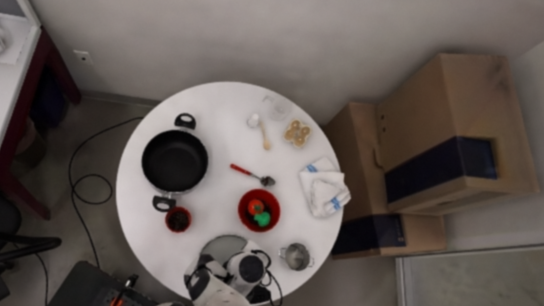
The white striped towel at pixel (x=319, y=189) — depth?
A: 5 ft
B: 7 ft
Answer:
A
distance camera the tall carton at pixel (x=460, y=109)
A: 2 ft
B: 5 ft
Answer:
B
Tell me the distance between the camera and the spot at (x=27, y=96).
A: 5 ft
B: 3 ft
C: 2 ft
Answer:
A
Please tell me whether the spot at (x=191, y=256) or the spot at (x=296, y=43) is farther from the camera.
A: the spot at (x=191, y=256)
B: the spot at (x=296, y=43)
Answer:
B
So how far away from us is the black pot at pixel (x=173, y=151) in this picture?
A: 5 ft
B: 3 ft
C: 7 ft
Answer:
A
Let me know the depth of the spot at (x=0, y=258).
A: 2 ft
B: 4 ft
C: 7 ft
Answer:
B
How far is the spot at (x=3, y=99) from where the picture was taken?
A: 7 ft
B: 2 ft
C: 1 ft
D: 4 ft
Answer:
D
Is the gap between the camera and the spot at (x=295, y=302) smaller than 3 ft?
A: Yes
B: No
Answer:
B
